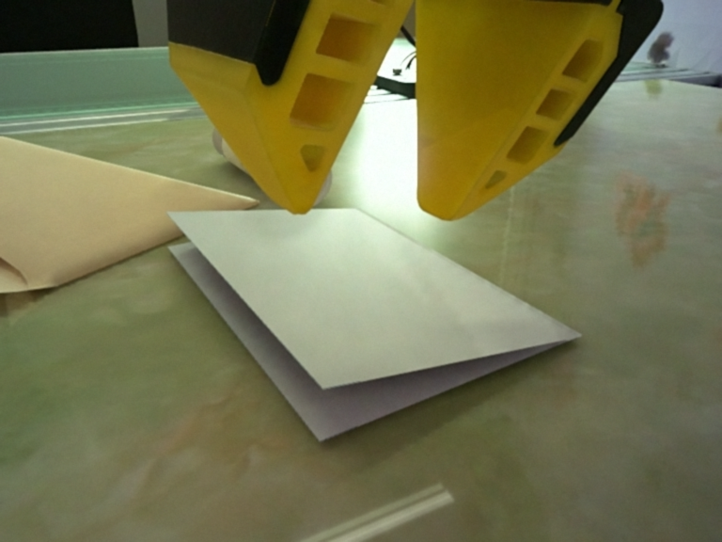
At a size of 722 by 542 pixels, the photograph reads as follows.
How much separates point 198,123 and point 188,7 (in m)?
0.332

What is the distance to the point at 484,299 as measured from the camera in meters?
0.184

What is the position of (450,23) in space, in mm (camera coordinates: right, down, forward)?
(24, -65, 156)

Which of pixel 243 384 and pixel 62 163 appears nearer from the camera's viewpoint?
pixel 243 384

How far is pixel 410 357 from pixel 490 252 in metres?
0.096

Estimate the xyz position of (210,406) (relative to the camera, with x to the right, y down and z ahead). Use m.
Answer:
(-0.037, 0.033, 0.143)

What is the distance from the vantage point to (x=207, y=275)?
202 mm

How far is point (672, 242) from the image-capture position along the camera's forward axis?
0.778 ft

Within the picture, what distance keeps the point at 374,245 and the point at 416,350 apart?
0.078 metres

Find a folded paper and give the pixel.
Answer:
(372, 293)

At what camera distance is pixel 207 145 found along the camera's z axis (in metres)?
0.370

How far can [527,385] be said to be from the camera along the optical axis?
0.498 feet

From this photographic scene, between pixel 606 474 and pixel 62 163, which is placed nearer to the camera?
pixel 606 474

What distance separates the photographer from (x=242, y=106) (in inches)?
4.02

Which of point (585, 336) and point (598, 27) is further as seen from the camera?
point (585, 336)

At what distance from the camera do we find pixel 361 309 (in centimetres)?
16.4

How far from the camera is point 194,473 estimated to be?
0.405ft

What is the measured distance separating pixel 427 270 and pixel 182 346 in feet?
0.274
